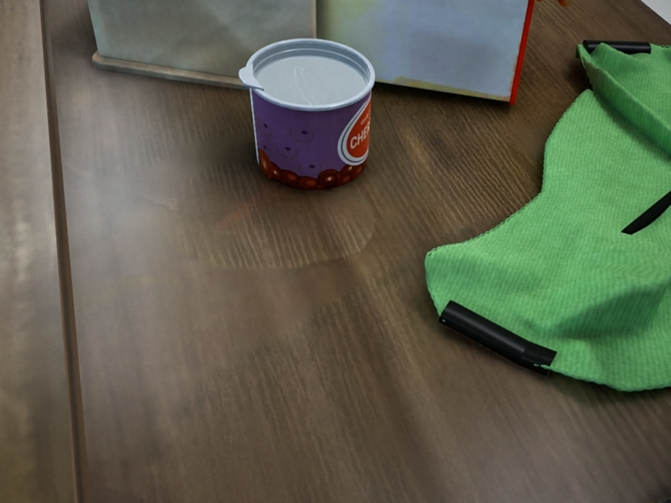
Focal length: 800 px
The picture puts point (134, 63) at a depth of 50.1 cm.
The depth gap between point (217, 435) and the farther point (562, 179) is 10.5 cm.
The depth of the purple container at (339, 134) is 39.9 cm.
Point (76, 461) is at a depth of 16.0 cm.
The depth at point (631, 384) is 32.7 cm.
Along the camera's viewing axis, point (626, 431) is 31.7 cm out.
